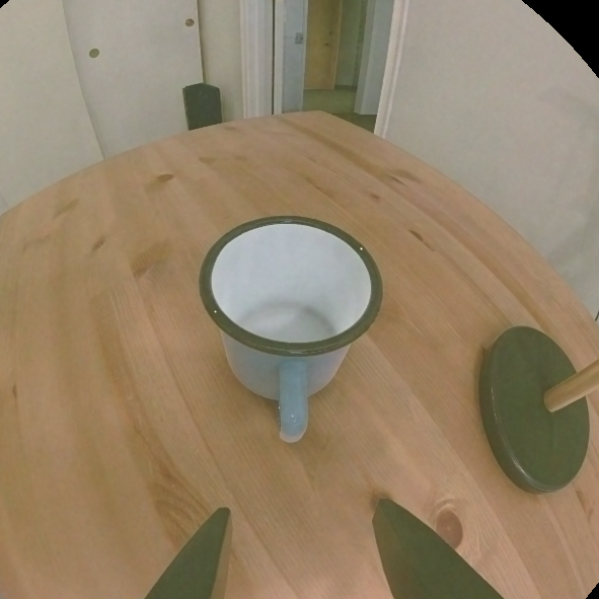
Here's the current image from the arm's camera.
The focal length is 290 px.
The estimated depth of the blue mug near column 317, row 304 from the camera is 0.213 m.
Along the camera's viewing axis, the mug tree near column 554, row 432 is 0.156 m out.
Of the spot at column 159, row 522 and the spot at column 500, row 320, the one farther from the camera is the spot at column 500, row 320.
